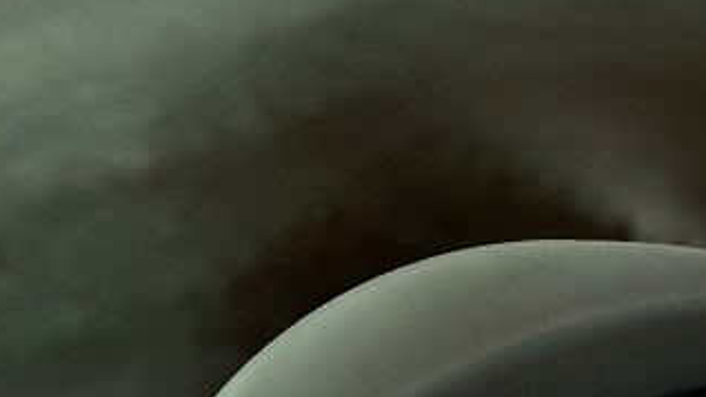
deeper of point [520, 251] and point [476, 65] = Point [476, 65].
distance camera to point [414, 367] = 12.2 centimetres.
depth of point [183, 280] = 19.9 centimetres.
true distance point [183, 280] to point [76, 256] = 1.2 centimetres.
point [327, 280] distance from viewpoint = 20.2 centimetres.
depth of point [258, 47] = 18.2 centimetres.
